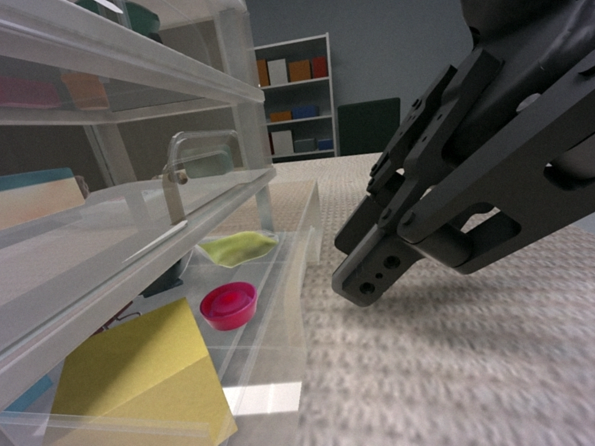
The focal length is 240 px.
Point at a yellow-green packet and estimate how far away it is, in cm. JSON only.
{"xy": [246, 249], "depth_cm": 18.0}
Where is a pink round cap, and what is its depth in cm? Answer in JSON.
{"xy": [231, 313], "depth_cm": 12.4}
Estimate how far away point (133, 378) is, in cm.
6.4
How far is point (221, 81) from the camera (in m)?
0.124
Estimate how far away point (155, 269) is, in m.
0.073
